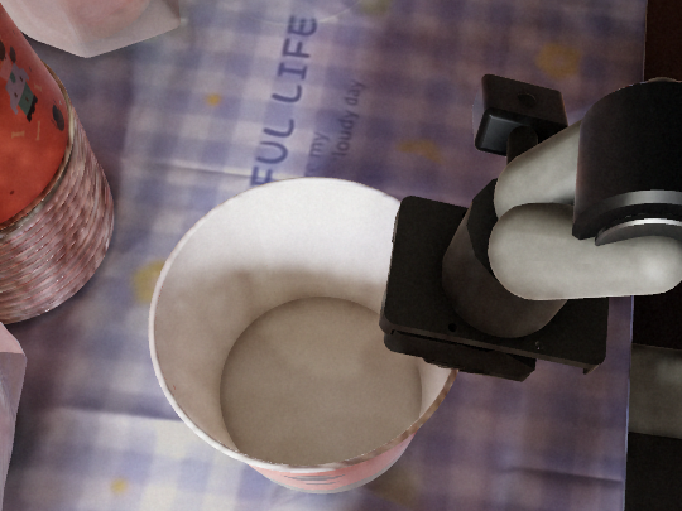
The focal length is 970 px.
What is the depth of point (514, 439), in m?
0.67
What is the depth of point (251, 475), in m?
0.66
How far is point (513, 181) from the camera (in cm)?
38.0
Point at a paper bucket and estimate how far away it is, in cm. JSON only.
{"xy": [311, 360], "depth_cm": 62.9}
